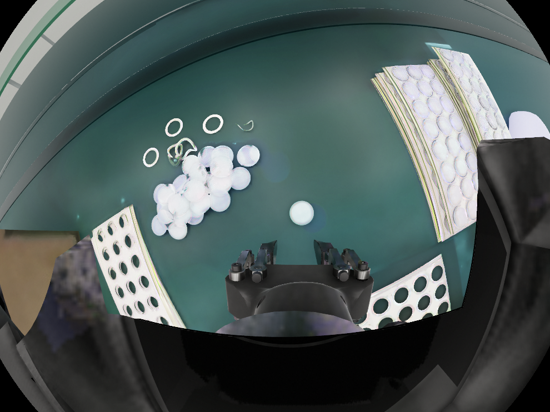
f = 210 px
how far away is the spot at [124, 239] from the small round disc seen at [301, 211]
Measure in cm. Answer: 28.6 centimeters.
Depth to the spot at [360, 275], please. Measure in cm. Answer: 11.7 centimeters.
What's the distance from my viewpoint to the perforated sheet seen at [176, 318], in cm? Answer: 27.7 centimeters.
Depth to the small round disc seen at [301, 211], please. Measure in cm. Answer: 27.7 centimeters.
